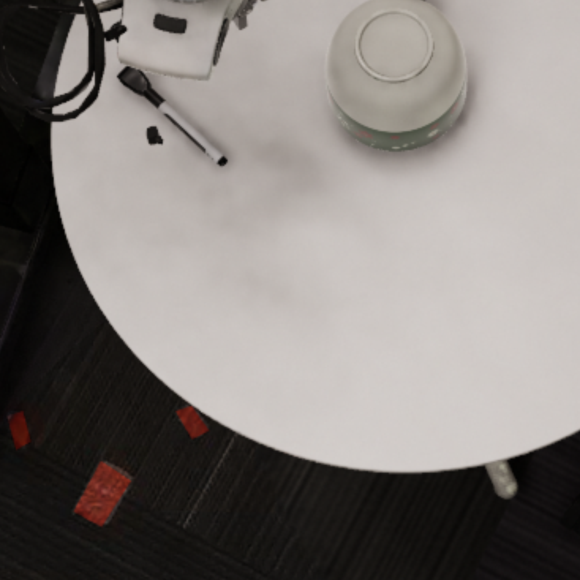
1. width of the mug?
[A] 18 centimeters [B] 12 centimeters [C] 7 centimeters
[B] 12 centimeters
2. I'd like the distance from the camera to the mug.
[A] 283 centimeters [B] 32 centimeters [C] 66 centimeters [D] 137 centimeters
[D] 137 centimeters
